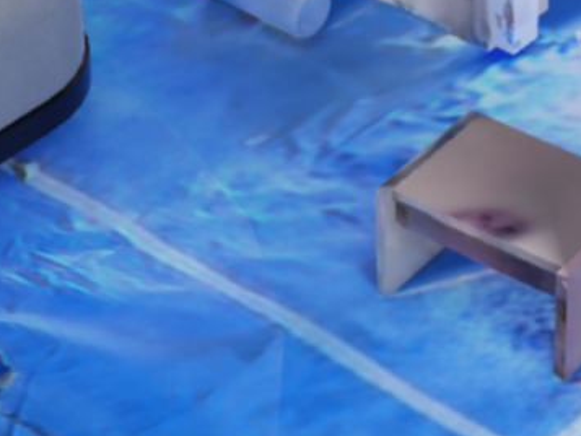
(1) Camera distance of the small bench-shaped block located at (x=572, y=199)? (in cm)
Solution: Roughly 347 cm
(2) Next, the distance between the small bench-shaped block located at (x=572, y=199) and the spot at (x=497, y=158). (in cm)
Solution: Roughly 11 cm
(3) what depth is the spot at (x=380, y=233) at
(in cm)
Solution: Roughly 353 cm
